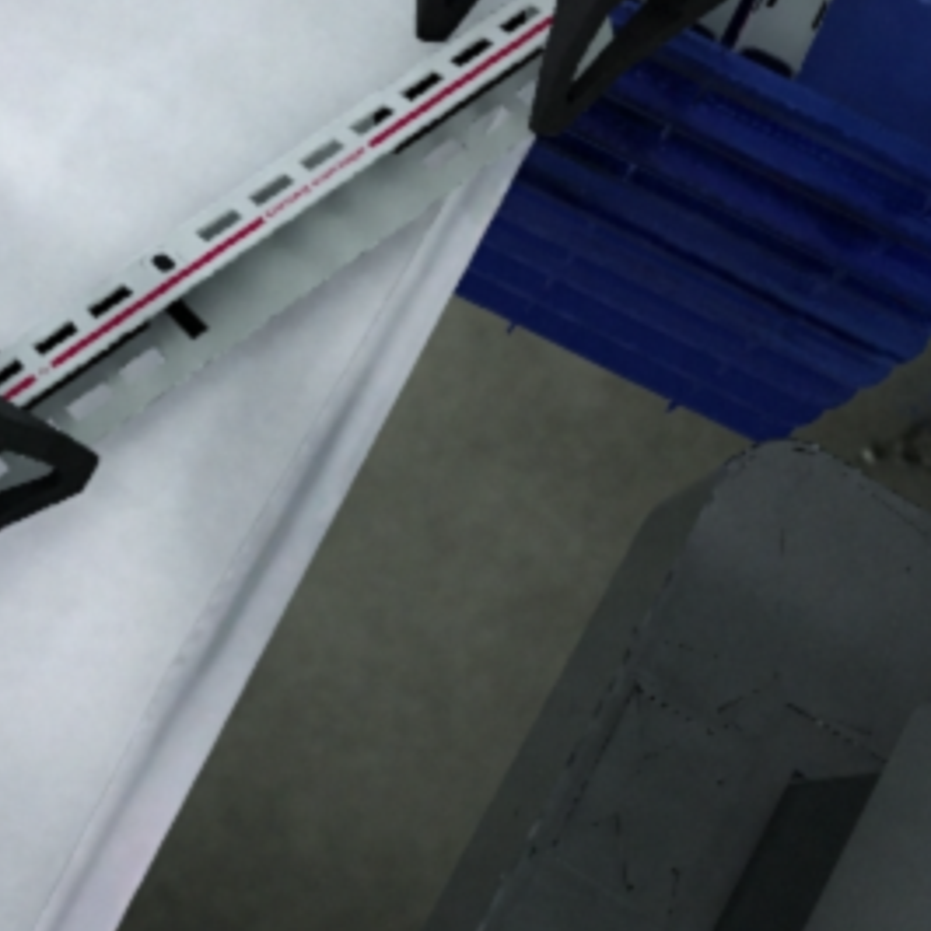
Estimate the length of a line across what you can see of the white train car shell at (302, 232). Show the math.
Actual size ≈ 4.4 cm
Edges: (260, 171), (331, 275)
Size in the image = √((331 − 260)² + (275 − 171)²) = 126 px
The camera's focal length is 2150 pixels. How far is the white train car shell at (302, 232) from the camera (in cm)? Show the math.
Distance from the camera = focal length × actual size ÷ size in the image = 2150 × 4.4 ÷ 126 = 75.1 cm
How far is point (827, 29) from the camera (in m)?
1.138
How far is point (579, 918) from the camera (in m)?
1.288
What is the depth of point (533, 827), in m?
1.296
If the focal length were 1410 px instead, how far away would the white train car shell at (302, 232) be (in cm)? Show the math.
Distance from the camera = focal length × actual size ÷ size in the image = 1410 × 4.4 ÷ 126 = 49.2 cm
